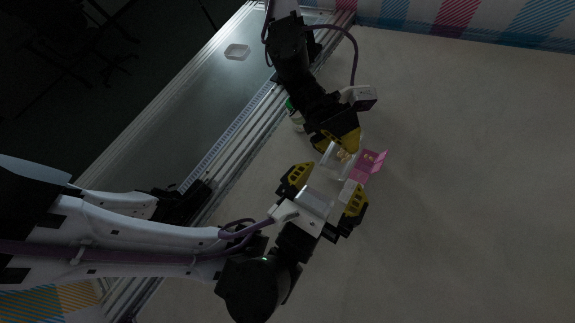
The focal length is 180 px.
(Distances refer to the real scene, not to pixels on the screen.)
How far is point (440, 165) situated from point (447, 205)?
0.088m

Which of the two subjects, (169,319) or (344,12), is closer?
(169,319)

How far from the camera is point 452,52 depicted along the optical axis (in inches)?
20.01

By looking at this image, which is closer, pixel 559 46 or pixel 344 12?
pixel 559 46

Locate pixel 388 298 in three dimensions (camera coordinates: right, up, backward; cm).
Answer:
(19.1, -25.9, -34.2)

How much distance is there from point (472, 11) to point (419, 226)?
62.8 cm

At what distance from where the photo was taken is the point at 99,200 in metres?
0.245

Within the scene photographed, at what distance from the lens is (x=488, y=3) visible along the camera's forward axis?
0.482 meters

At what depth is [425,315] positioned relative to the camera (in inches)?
12.60

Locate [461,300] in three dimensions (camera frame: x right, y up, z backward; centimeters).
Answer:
(30.3, -24.3, -31.5)

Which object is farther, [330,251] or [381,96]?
[381,96]

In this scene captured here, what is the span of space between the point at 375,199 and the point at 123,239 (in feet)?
1.415

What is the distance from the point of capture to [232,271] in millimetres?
190

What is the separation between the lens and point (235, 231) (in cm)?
29.7

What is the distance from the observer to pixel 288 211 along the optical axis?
205mm

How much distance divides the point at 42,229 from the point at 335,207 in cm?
42.3

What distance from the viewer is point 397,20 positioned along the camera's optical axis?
0.633 metres
